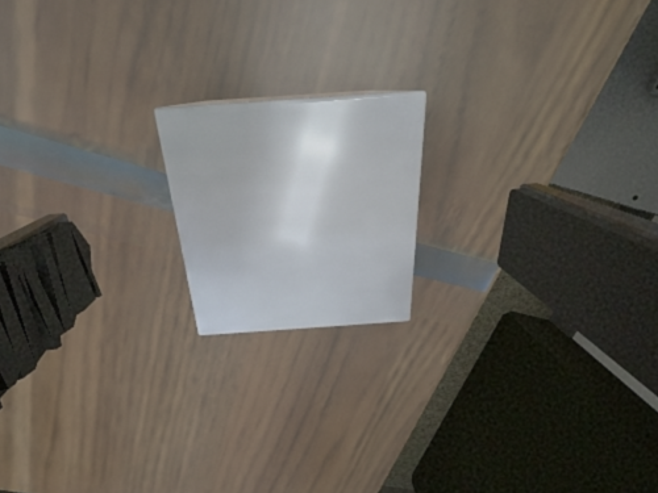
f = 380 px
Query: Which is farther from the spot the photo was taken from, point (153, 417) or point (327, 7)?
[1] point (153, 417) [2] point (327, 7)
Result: 1
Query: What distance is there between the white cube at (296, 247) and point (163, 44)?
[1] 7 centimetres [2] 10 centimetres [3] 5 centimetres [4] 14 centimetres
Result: 2
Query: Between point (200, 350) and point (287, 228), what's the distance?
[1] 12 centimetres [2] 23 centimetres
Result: 1
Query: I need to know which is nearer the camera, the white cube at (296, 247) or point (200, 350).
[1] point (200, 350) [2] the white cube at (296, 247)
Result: 2
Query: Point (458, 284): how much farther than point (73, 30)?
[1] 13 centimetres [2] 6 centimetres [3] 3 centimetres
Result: 2
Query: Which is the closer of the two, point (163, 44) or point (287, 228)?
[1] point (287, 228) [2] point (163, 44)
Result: 1
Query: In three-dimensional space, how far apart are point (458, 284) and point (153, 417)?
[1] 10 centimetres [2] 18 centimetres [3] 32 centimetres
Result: 2
